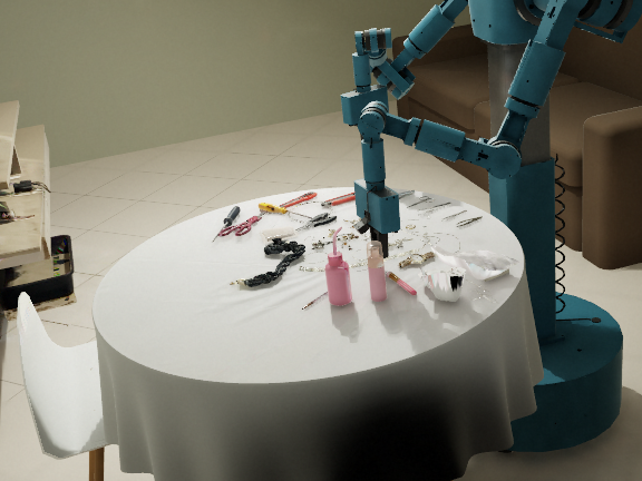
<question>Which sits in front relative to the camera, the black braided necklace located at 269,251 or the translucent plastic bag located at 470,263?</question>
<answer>Going with the translucent plastic bag.</answer>
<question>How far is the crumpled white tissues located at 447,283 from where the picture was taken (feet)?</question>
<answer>5.8 feet or so.</answer>
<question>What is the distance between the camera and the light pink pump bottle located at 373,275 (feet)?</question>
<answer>About 5.9 feet from the camera.</answer>
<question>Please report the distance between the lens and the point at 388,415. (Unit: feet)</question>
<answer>Somewhere near 5.4 feet.</answer>
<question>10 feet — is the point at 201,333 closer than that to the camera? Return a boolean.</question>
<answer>True</answer>
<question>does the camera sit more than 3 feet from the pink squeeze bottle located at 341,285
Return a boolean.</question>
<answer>True</answer>
